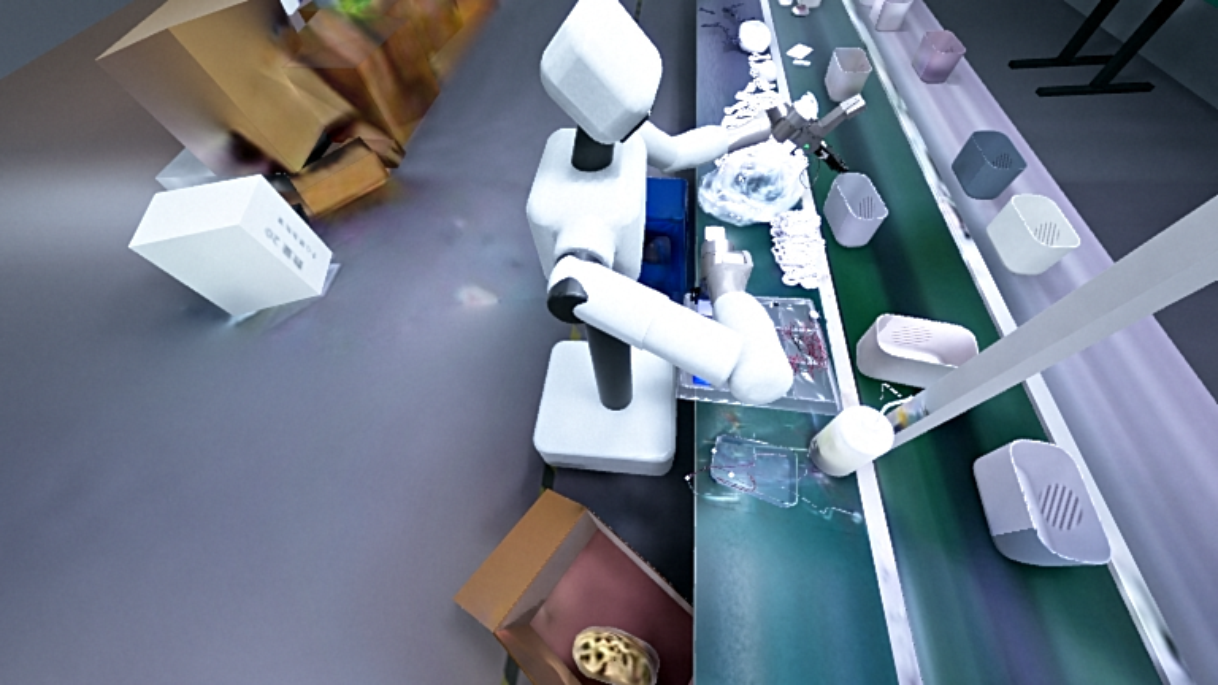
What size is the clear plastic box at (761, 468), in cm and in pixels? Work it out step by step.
Real size: about 19.1 cm
Endpoints: (712, 450), (797, 482)
Apparent size = sqrt((797 - 712)^2 + (482 - 450)^2) = 91 px
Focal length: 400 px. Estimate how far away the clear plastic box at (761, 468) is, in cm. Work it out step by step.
Depth = focal length * real size / apparent size = 400 * 19.1 / 91 = 84.0 cm
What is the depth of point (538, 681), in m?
1.02
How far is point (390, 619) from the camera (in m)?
1.42
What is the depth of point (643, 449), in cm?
141.6
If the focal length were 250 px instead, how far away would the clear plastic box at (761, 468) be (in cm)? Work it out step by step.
Depth = focal length * real size / apparent size = 250 * 19.1 / 91 = 52.5 cm
